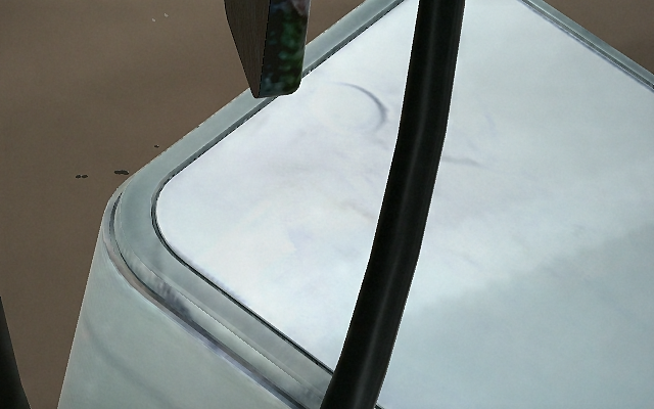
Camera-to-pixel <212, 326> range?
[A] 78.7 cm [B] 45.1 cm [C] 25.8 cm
[B] 45.1 cm
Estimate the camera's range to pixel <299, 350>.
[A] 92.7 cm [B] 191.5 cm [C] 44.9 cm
[C] 44.9 cm
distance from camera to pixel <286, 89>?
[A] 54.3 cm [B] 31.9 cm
[B] 31.9 cm
